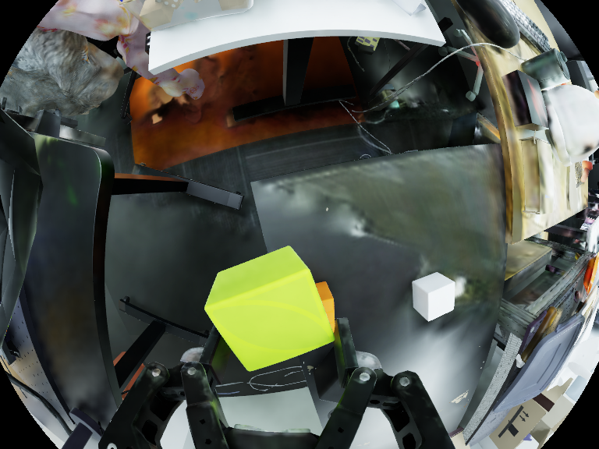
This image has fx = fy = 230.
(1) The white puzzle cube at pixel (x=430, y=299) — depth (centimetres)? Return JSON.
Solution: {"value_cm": 28.9}
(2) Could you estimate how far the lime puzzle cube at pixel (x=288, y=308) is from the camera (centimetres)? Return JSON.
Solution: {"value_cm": 10.6}
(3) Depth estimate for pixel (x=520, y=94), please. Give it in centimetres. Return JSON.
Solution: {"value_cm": 24.3}
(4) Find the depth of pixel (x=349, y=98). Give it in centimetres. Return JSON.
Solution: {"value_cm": 98.7}
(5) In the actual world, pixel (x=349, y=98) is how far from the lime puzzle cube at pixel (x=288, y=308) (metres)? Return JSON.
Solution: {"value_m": 1.133}
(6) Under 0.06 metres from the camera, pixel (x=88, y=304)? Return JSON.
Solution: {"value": false}
